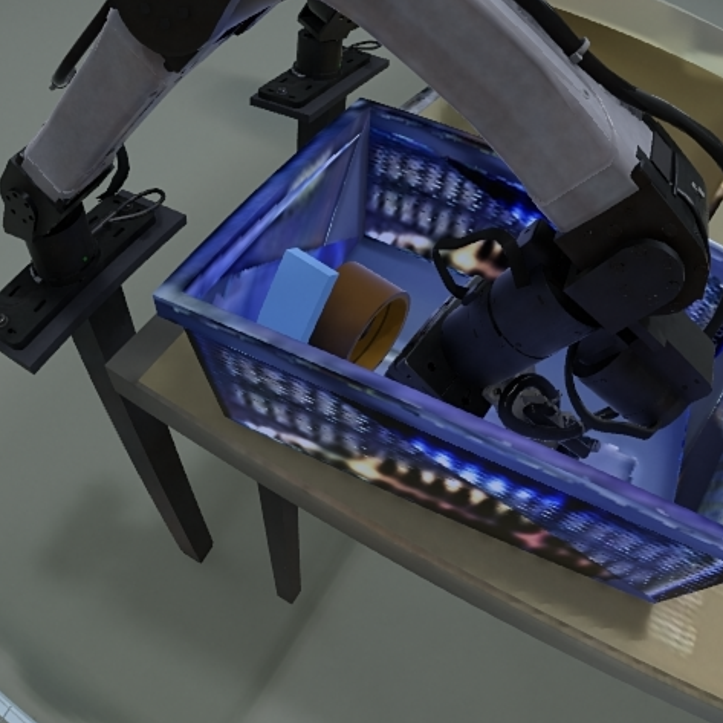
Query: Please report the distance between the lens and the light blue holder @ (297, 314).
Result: 40.6 centimetres
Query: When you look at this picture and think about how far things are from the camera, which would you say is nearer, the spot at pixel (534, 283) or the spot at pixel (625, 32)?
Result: The spot at pixel (534, 283)
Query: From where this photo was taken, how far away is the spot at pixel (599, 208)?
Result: 23.9 centimetres
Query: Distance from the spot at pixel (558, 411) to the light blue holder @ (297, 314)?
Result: 18.7 centimetres
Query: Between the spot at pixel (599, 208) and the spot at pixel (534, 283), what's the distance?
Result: 7.1 centimetres
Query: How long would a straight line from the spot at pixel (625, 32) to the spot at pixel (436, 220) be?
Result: 28.6 centimetres
